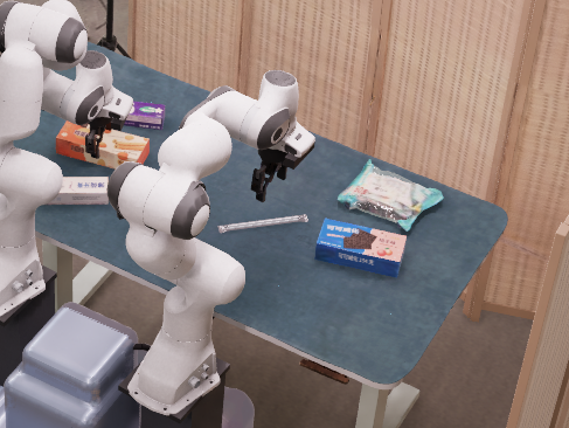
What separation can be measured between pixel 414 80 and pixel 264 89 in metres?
1.265

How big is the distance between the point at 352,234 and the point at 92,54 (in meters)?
0.773

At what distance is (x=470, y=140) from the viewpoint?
4976 mm

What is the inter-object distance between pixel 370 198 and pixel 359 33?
0.787m

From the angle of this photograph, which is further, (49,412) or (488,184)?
(488,184)

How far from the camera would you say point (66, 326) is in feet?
13.541

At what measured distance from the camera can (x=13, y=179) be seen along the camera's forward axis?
156.76 inches

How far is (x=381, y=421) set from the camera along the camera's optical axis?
4.803 metres

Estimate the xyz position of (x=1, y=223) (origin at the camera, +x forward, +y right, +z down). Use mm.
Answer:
(4083, -650, 23)

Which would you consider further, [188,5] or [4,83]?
[188,5]

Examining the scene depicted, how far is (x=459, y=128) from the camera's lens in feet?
16.363

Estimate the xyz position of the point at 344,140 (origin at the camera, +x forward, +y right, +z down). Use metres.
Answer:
(5.406, 0.181, -0.222)

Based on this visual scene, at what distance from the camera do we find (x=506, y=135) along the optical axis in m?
4.844

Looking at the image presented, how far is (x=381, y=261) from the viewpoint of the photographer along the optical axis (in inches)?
170.94

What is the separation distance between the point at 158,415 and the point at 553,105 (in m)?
1.401

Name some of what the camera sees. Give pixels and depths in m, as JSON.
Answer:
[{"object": "blue cookie box", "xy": [373, 247], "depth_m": 4.359}, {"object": "clear plastic wrapped straw", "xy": [291, 220], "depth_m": 4.476}]

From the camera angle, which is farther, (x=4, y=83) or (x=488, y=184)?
(x=488, y=184)

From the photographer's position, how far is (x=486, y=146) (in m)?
4.934
